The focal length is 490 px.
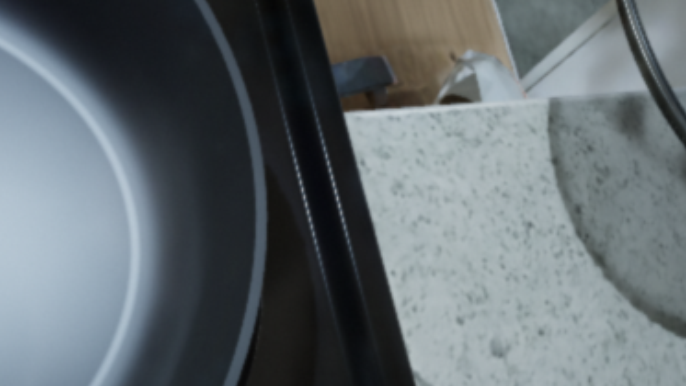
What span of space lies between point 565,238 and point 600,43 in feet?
3.096

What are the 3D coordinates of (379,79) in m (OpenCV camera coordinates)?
(0.102, -0.275, 1.318)

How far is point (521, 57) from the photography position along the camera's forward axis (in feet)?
5.309

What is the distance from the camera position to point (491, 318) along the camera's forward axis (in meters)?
0.289

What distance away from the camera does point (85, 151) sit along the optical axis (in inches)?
7.51

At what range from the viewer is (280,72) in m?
0.243

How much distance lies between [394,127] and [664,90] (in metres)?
0.147

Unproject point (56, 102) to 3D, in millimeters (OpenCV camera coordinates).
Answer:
(-105, -31, 195)

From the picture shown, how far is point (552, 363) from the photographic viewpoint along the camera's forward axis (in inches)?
11.44

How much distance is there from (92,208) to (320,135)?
0.095m

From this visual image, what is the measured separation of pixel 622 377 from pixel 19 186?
349mm

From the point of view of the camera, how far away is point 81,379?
0.161 m

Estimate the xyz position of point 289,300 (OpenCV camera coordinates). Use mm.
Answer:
(-22, 48, 207)

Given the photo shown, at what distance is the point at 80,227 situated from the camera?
180mm

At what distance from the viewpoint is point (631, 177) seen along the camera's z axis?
36.8cm

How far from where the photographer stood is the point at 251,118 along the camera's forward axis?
0.477ft
